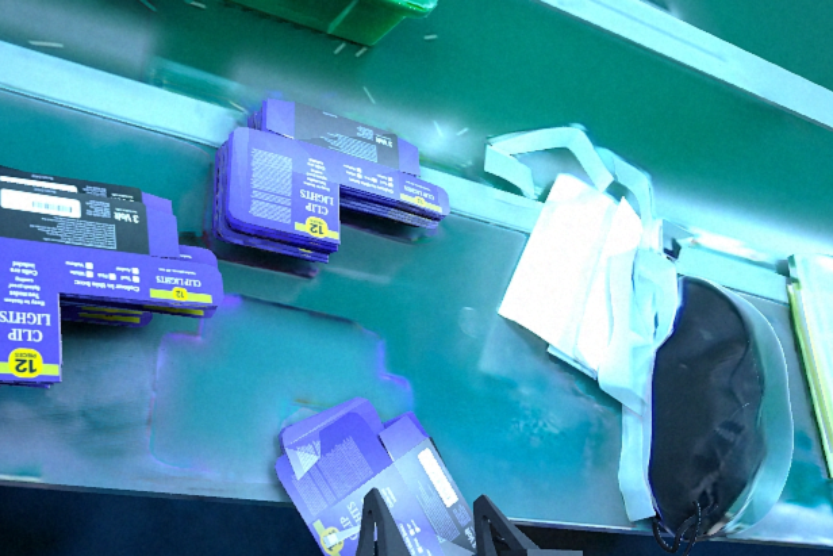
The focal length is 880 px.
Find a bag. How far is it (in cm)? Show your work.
Position in the image: (733, 390)
Edge pixels: (718, 284), (718, 537)
Size in pixels = 537 - 284 = 253 px
Physical size ≈ 26.6 cm
Distance from the camera = focal length * physical size / size in pixels = 880 * 26.6 / 253 = 92.5 cm
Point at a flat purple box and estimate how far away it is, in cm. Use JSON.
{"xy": [304, 186], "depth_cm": 72.5}
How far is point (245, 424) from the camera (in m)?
0.675
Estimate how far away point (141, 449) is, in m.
0.627
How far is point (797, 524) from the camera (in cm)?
95.9
